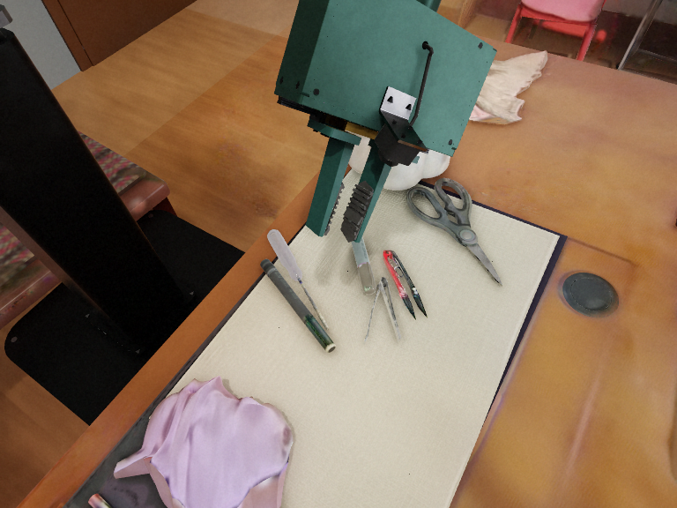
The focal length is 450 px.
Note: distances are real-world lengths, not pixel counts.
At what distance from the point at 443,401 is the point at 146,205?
36.80 inches

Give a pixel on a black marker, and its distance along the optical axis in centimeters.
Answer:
(315,326), 51.9 centimeters

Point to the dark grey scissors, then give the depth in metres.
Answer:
(465,240), 0.583 metres

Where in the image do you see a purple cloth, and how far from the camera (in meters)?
(189, 429), 0.418 meters

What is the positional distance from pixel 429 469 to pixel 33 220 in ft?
1.977

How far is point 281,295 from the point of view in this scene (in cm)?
56.3

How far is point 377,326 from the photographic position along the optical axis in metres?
0.531

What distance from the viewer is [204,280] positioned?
3.395 feet

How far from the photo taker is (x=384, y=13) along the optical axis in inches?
11.61

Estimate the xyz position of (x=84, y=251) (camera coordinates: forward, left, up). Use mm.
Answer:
(724, 405, 4)

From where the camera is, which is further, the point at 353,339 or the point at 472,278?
the point at 472,278

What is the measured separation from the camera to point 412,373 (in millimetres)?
496

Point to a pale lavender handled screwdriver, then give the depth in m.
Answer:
(278, 243), 0.588 m

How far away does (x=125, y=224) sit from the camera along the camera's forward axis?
2.535 feet

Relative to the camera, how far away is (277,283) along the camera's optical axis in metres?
0.557

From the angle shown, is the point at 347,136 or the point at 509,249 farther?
the point at 509,249

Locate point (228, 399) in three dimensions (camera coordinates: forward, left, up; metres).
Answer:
(0.429, 0.104, -0.137)

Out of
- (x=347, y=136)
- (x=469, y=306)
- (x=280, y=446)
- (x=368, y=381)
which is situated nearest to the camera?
(x=347, y=136)

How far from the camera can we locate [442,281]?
56.2cm

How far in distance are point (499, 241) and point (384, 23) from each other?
14.61 inches

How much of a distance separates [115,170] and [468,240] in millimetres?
968
